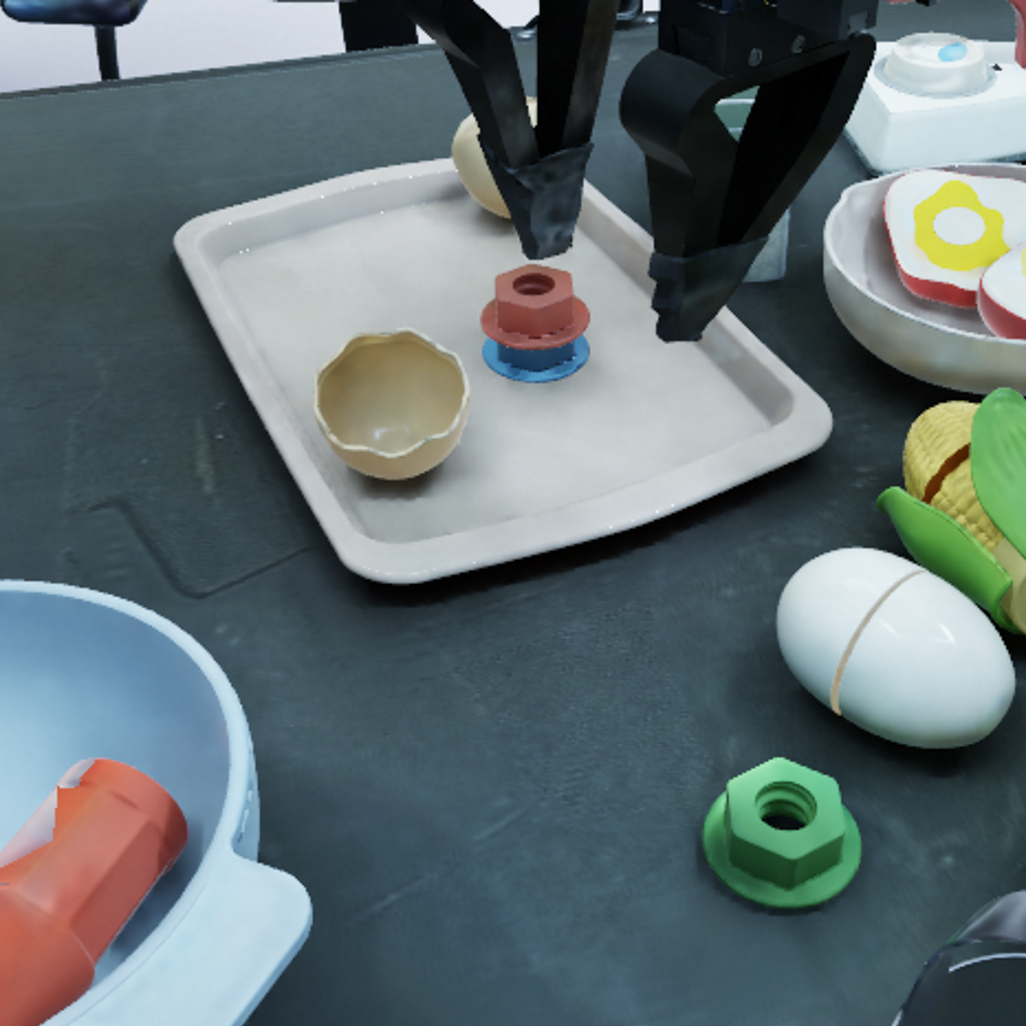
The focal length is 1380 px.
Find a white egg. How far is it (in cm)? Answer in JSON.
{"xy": [811, 610], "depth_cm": 31.1}
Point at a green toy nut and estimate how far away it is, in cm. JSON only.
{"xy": [831, 839], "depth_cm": 28.6}
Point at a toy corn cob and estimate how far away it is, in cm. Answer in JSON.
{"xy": [1018, 476], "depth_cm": 33.0}
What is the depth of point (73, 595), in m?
0.287
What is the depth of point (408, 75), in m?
0.618
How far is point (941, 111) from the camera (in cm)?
52.4
